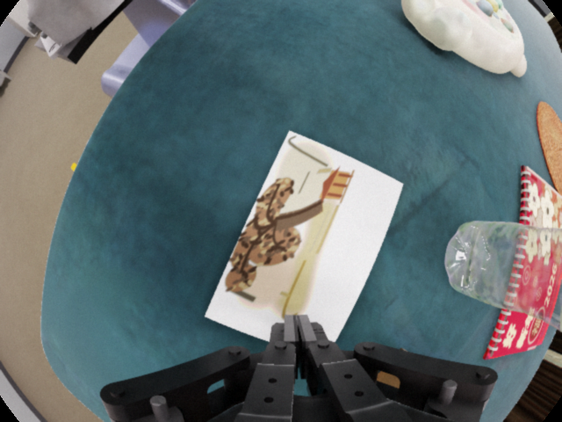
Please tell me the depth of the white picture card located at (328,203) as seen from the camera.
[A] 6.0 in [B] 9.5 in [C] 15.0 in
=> A
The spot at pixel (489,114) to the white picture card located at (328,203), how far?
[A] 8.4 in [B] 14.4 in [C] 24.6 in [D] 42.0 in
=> A
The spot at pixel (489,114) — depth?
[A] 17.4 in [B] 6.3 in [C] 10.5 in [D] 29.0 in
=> B
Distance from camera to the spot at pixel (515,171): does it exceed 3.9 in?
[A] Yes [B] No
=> A
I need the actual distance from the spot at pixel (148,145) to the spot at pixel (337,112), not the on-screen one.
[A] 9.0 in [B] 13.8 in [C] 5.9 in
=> C
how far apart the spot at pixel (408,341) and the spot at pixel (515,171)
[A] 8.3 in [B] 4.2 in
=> A
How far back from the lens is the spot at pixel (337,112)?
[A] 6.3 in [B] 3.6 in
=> A
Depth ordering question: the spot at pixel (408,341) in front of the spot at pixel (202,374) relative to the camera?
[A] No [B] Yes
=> A
